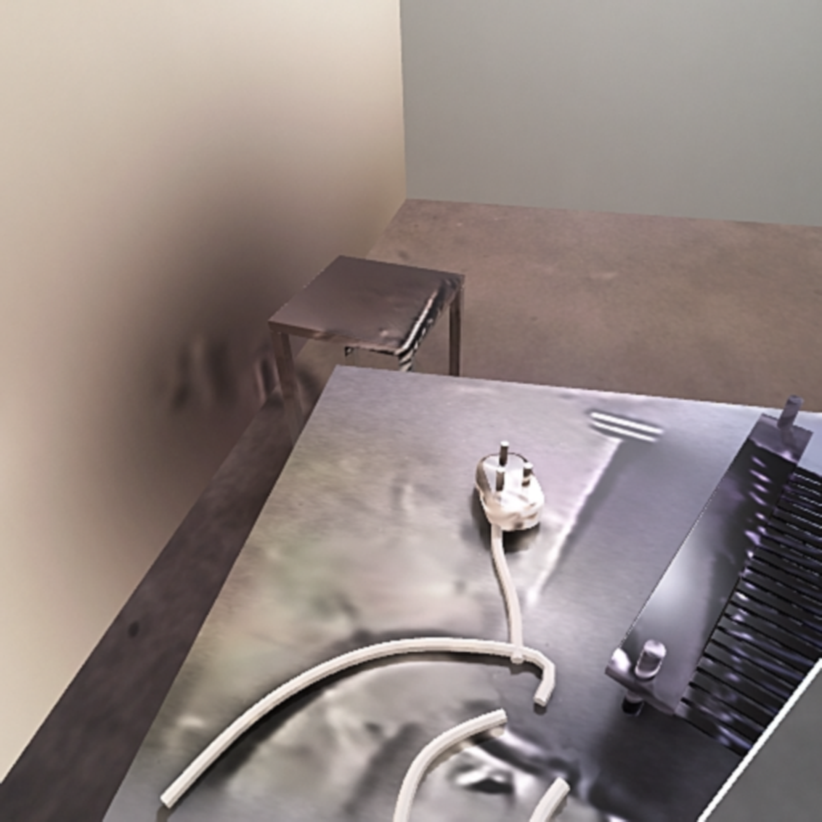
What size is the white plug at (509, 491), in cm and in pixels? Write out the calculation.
Physical span ≈ 6.2 cm
Endpoints: (497, 454), (522, 529)
Span in pixels = √((522 − 497)² + (529 − 454)²) = 79 px
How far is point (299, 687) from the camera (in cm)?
36.7
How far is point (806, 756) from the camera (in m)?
0.16
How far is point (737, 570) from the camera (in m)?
0.38
